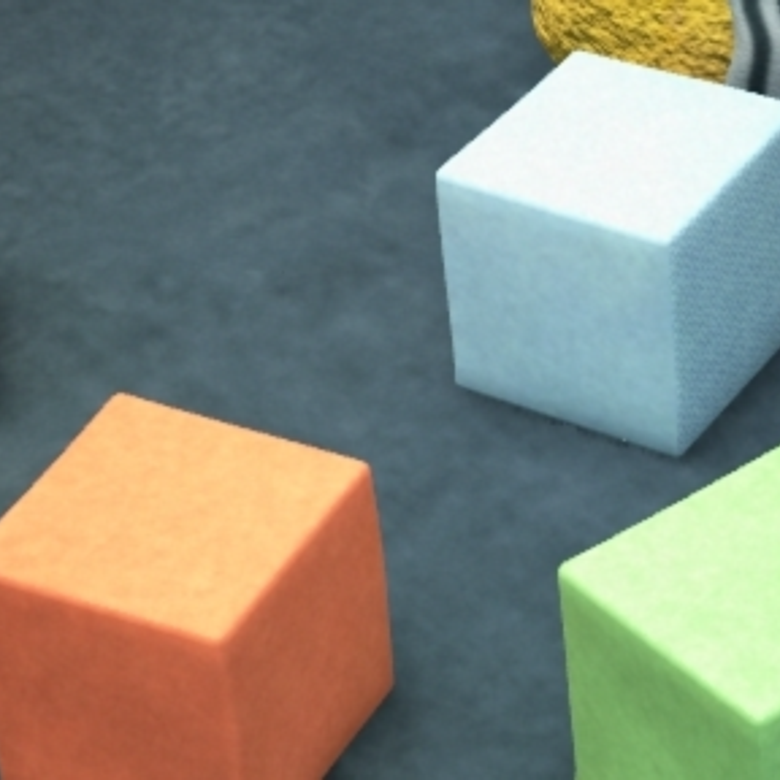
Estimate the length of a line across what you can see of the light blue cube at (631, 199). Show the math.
Real size ≈ 9.6 cm
Endpoints: (575, 425), (664, 70)
Size in the image = √((664 − 575)² + (425 − 70)²) = 366 px
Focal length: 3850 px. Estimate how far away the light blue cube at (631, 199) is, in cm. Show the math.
Depth = focal length × real size / size in the image = 3850 × 9.6 / 366 = 101.0 cm
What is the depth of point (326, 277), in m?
1.074
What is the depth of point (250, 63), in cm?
116.7
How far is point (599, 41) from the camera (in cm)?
106.0
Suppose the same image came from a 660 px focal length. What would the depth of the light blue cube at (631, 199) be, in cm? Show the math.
Depth = focal length × real size / size in the image = 660 × 9.6 / 366 = 17.3 cm
